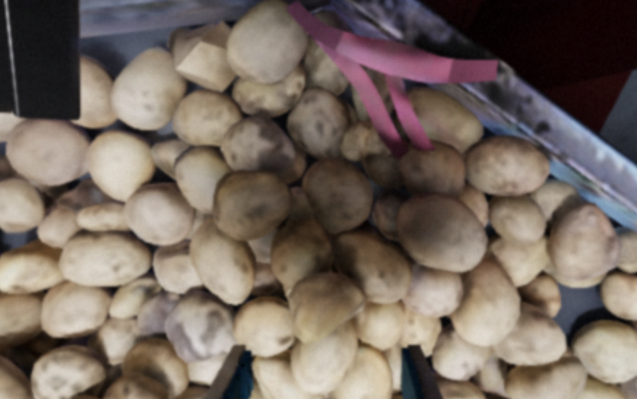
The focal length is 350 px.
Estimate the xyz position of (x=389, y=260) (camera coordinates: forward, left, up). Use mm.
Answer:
(227, -48, -40)

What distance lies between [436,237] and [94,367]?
0.252 meters

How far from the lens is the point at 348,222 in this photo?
24.3 centimetres

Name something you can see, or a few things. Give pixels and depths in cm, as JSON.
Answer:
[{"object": "loose potato", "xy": [322, 301], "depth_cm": 19.8}]

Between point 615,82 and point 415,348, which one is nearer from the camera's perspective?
point 415,348

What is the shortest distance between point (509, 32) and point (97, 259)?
50.2cm

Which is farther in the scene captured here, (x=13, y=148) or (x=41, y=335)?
(x=41, y=335)

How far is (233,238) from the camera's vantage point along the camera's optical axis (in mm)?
243

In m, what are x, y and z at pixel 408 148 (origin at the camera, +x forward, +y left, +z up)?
(0.235, -0.062, 0.035)

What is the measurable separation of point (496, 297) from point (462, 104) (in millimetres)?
138

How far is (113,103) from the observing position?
240 millimetres

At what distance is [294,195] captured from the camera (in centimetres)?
24.7

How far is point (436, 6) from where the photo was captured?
64.1cm

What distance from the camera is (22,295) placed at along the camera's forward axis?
27.4 cm

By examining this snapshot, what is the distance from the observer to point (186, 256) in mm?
268

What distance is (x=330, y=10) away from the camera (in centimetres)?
23.8

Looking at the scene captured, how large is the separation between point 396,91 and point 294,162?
8.5 centimetres

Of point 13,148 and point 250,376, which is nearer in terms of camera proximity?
point 250,376
